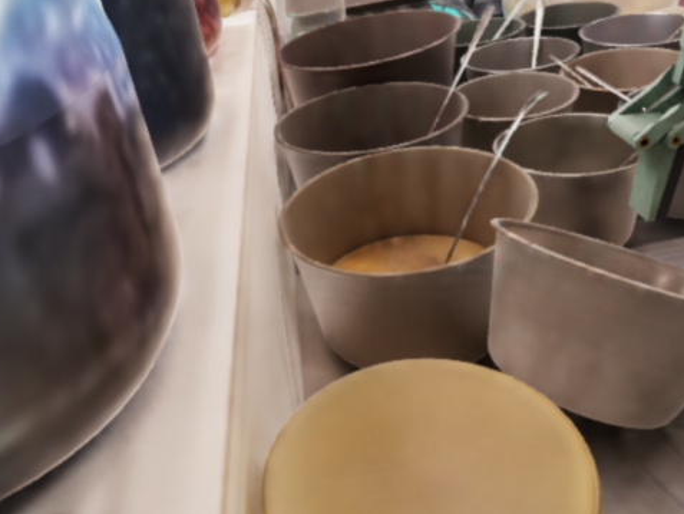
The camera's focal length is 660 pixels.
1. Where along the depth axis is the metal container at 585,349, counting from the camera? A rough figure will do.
The estimated depth of the metal container at 585,349 from the camera is 34 centimeters.
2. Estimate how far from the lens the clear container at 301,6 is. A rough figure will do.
The z-distance from the camera to the clear container at 301,6 is 93 centimeters.
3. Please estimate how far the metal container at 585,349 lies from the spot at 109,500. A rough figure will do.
Going straight from the metal container at 585,349 to the spot at 109,500 covers 24 centimeters.
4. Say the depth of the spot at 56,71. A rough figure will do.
The picture puts the spot at 56,71 at a depth of 17 centimeters.
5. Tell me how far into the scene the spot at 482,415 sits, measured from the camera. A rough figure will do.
Relative to the camera, the spot at 482,415 sits at a depth of 24 centimeters.
